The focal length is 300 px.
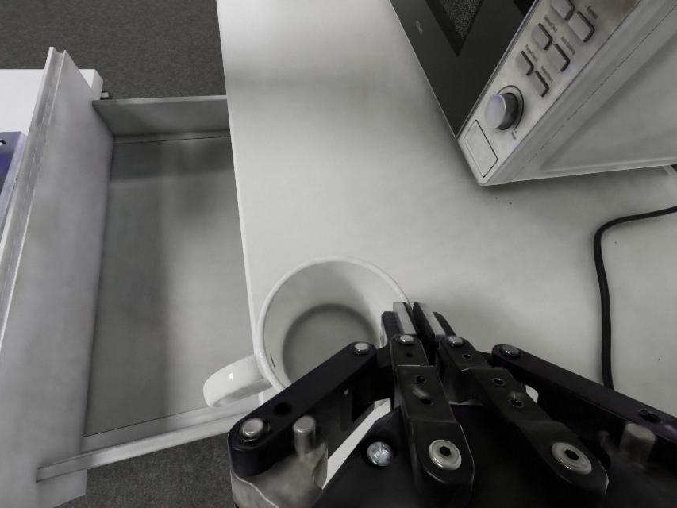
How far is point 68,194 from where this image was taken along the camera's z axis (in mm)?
428

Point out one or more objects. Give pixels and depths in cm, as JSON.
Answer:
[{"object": "power cable", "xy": [604, 308], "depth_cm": 30.1}]

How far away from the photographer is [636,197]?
38.3 cm

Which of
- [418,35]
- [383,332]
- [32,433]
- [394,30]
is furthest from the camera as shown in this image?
[394,30]

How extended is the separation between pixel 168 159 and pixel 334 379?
606 mm

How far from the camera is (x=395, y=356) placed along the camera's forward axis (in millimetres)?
107

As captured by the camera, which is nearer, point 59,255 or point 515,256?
point 515,256

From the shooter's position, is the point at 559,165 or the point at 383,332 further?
the point at 559,165

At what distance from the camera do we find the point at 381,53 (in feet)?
1.496

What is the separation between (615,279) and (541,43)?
256 millimetres

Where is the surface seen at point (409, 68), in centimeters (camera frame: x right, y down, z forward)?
(10.5, -27.4, 44.8)

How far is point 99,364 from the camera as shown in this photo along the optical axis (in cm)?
41.6

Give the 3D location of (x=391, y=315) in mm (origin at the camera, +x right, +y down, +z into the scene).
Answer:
(27, 31, 152)

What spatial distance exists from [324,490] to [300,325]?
0.577ft

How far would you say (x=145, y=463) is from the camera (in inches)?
36.81

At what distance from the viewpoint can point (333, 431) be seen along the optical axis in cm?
9.6

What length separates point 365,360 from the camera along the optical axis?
0.348 feet

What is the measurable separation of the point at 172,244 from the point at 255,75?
28.6cm
